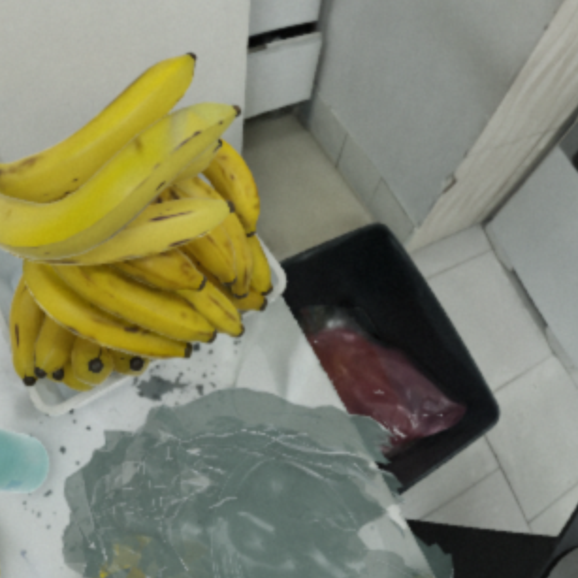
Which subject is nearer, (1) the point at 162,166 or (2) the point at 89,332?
(1) the point at 162,166

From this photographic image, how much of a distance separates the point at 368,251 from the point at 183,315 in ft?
2.439

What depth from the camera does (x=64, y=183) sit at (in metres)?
0.300

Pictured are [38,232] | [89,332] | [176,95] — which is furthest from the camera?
[89,332]

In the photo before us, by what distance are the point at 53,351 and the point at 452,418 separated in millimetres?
754

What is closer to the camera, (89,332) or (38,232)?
(38,232)

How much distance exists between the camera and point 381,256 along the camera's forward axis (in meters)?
1.058

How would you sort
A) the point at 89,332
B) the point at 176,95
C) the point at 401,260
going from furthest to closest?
the point at 401,260, the point at 89,332, the point at 176,95

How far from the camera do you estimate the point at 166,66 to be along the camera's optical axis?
31.5 centimetres

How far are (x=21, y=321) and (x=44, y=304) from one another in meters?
0.108

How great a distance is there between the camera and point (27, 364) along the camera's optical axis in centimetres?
42.5

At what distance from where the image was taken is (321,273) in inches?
41.74

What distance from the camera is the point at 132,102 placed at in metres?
0.300

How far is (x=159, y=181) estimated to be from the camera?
0.927 ft

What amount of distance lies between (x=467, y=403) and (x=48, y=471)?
80.1 cm

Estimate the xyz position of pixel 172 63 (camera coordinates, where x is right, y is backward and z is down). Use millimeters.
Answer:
(-75, -319, -156)

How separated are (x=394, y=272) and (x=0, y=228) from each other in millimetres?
852

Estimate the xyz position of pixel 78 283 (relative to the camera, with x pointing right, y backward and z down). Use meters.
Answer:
(-0.155, -0.355, -0.008)

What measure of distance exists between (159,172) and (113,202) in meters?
0.030

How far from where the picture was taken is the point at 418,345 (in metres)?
1.061

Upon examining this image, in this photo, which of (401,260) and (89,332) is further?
(401,260)

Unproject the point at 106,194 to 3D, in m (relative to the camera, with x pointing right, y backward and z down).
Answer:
(-0.100, -0.270, -0.055)

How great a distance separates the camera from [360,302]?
3.993 feet
